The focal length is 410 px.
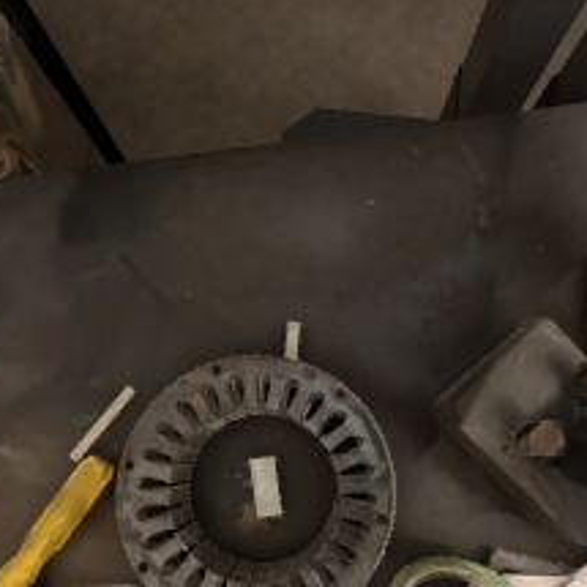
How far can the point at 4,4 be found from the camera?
0.707m

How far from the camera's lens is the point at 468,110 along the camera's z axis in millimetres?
431

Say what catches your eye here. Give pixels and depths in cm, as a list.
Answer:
- dark metal stand (506,402): 18.4 cm

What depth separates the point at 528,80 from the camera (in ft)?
1.303

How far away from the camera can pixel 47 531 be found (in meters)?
0.172

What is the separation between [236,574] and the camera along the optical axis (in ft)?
0.500

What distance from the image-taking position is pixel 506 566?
0.543 feet
